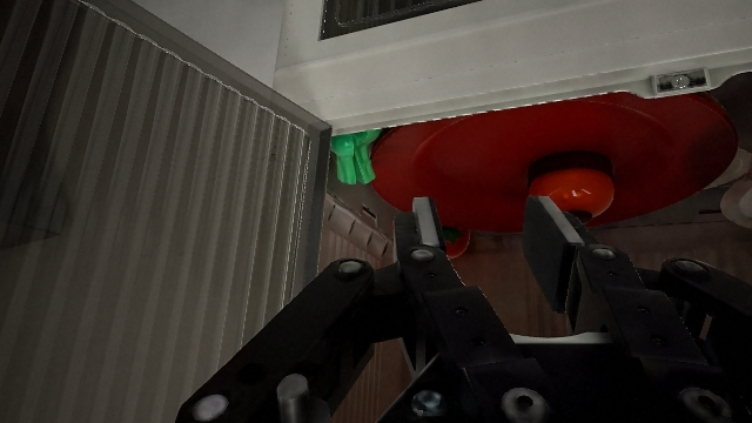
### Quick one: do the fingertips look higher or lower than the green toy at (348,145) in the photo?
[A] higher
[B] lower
[B]

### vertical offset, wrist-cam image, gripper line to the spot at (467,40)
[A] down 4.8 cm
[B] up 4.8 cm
[B]

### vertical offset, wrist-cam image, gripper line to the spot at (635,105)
Up 1.2 cm.

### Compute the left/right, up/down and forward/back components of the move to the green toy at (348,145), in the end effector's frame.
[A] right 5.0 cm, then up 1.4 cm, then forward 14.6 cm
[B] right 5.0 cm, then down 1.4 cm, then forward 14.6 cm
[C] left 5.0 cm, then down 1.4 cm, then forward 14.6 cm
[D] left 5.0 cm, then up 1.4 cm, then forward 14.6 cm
[C]

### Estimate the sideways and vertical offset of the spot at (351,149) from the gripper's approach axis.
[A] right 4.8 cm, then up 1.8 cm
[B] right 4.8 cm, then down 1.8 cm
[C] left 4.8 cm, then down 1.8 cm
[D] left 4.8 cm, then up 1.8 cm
[C]

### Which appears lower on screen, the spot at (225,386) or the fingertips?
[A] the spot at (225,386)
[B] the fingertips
[A]

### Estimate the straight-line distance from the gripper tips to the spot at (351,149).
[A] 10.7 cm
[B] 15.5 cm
[B]

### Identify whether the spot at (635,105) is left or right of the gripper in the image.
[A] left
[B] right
[B]

